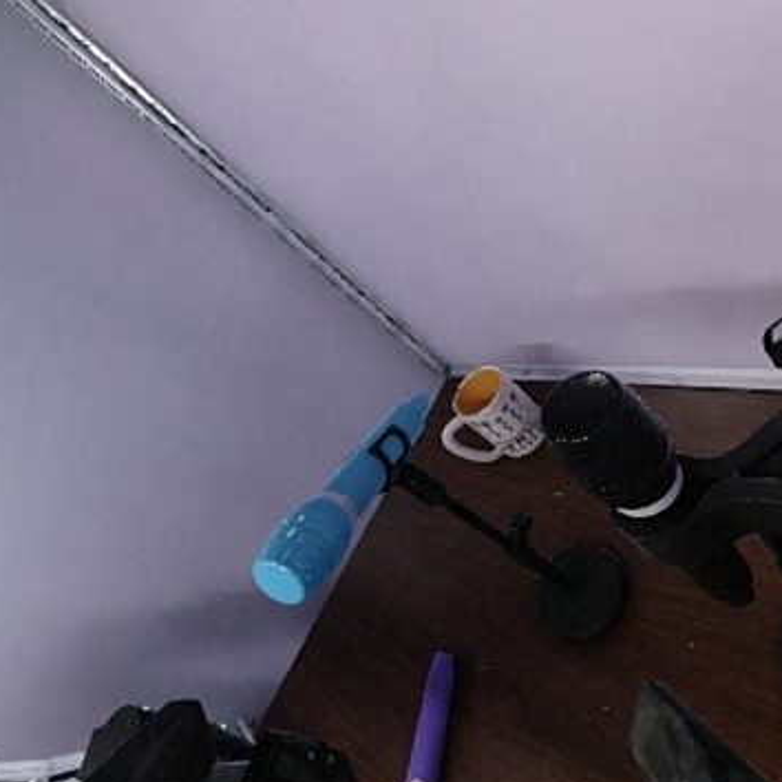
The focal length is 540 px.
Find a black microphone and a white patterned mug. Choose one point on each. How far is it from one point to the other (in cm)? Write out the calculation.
Black microphone: at (635, 469), depth ~ 21.9 cm
White patterned mug: at (504, 420), depth ~ 74.7 cm
Gap across the image ~ 4.0 cm
Depth gap = 74.7 - 21.9 = 52.8 cm
Total distance = sqrt(gap across the image**2 + depth gap**2) = sqrt(4.0**2 + 52.8**2) = 53.0 cm
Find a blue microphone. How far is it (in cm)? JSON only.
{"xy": [301, 537], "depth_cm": 32.5}
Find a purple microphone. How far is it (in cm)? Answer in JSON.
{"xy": [440, 690], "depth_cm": 66.0}
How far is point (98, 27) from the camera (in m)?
0.657
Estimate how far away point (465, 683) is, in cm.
67.5
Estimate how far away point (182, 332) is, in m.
0.807
